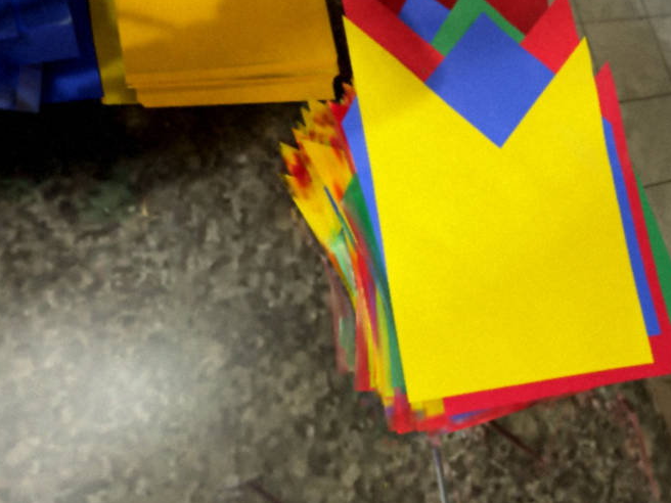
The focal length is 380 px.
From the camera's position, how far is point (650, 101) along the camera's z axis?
133.9 centimetres

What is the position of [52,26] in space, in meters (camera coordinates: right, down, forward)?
(-0.156, -0.125, 0.223)

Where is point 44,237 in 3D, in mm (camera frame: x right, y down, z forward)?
(-186, -9, 257)

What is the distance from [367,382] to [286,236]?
118 mm

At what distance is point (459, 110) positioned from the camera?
18.7 cm

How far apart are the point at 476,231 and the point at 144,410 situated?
228 mm

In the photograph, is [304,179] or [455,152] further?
[304,179]

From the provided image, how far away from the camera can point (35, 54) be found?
0.769 feet

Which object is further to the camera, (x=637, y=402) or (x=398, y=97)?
(x=637, y=402)

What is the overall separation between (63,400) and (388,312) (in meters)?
0.207

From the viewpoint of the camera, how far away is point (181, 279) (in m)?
0.266

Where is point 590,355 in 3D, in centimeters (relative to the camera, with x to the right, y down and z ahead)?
(12.2, 5.0, 17.6)

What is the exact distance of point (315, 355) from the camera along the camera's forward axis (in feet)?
0.890

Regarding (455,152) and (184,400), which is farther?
(184,400)

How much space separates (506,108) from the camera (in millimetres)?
191

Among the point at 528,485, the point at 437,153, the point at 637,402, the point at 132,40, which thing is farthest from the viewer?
the point at 637,402

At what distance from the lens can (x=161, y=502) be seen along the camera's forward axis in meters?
0.242

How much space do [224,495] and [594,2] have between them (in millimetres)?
1856

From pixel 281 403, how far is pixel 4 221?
212 millimetres

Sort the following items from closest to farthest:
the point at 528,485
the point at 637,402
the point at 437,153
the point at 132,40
the point at 437,153
the point at 132,40
the point at 528,485
the point at 637,402

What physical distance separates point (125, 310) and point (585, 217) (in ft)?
0.911

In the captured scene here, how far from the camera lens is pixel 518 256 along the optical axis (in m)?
0.180

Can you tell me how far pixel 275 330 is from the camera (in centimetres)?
27.0
